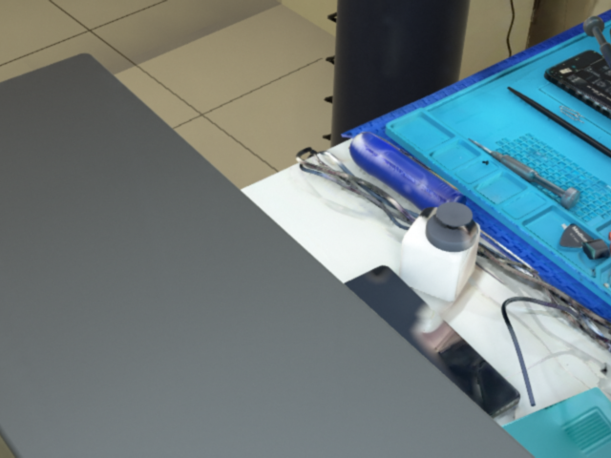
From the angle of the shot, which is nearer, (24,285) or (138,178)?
(24,285)

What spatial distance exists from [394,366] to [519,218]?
1.524 feet

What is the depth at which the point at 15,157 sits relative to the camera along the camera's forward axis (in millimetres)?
569

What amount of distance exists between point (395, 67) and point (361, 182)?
20.01 inches

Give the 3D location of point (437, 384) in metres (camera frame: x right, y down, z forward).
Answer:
(0.058, 0.068, 0.460)

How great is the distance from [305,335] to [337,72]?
103.7 cm

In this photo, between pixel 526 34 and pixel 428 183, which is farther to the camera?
pixel 526 34

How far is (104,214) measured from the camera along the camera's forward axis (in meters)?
0.537

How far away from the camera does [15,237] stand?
1.715 ft

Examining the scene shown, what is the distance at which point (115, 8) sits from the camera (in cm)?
266.3

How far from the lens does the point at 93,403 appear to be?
1.469 feet

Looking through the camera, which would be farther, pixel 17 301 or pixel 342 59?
pixel 342 59

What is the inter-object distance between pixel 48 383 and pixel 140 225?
105 mm

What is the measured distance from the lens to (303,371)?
0.463m

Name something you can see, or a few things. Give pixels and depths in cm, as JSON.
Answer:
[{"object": "small black block", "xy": [590, 247], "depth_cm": 87.1}]

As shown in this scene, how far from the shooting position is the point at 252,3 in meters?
2.698

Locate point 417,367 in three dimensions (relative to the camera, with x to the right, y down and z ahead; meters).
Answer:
(0.050, 0.061, 0.466)

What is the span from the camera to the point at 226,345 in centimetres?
47.3
